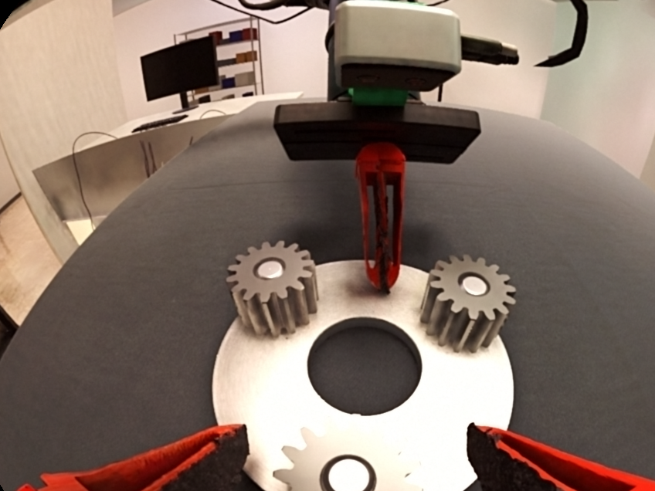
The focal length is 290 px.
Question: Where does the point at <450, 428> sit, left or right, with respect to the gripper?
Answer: Right.

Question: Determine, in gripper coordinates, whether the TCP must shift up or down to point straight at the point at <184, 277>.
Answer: Up.

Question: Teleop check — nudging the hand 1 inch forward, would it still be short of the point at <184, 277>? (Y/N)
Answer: Y.

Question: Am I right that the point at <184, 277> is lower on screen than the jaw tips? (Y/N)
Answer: N.

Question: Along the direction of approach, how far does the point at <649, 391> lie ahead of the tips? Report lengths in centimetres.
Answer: 2.8 centimetres.

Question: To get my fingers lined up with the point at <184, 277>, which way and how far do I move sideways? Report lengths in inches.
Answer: 4.5 inches to the left.

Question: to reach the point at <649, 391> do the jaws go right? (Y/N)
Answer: Y.

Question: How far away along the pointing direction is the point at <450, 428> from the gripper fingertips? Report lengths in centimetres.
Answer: 2.7 centimetres.

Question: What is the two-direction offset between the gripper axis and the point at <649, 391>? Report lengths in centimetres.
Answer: 17.4 centimetres to the right and 1.7 centimetres down.

